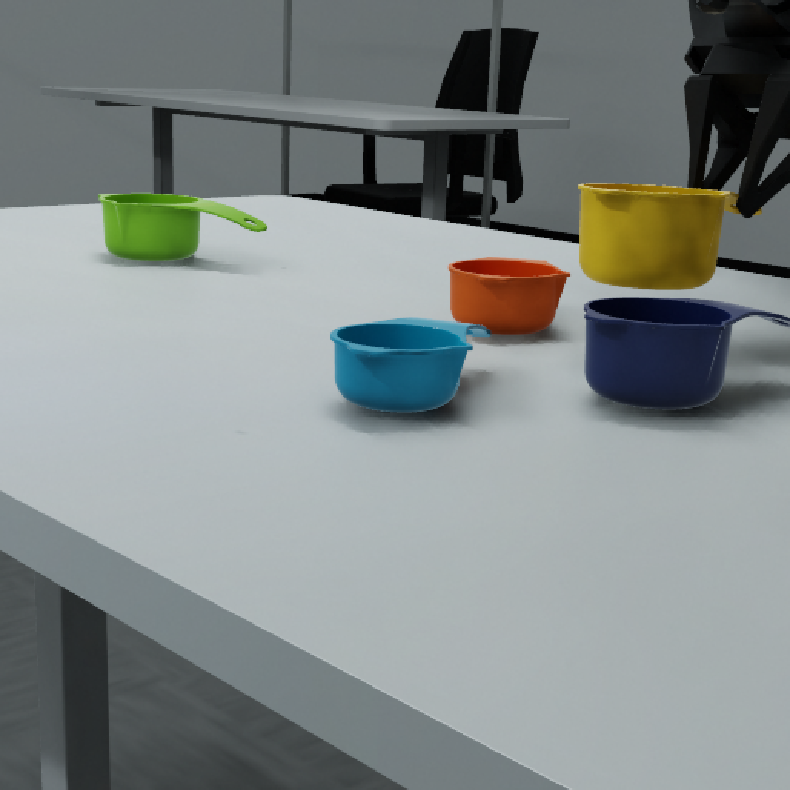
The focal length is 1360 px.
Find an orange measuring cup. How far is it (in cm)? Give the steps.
Pixel: (523, 289)
Edge pixels: (450, 295), (560, 295)
Span in pixels = 560 - 450 = 110 px
Physical span: about 6.8 cm
Depth = focal length * physical span / span in pixels = 1360 * 6.8 / 110 = 84.1 cm
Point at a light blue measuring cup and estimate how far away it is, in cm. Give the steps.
Pixel: (386, 374)
Edge pixels: (333, 364), (463, 364)
Span in pixels = 463 - 333 = 130 px
Physical span: about 6.1 cm
Depth = focal length * physical span / span in pixels = 1360 * 6.1 / 130 = 63.8 cm
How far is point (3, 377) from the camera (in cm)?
68.0
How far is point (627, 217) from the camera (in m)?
0.740
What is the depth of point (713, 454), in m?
0.601
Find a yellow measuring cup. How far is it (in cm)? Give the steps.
Pixel: (669, 242)
Edge pixels: (579, 235), (719, 239)
Span in pixels = sqrt((719 - 579)^2 + (239 - 235)^2) = 140 px
Physical span: about 7.7 cm
Depth = focal length * physical span / span in pixels = 1360 * 7.7 / 140 = 74.8 cm
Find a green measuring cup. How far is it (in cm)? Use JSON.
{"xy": [149, 220], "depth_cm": 103.4}
